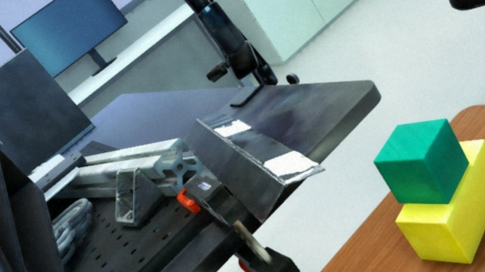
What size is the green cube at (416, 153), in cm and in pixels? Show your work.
Physical size ≈ 4.5 cm
Edge pixels: (401, 124), (442, 203)
Size in the image = √((442 − 401)² + (203 − 124)²) = 89 px
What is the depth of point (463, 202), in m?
0.230
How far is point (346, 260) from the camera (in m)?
0.284
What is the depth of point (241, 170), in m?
0.401
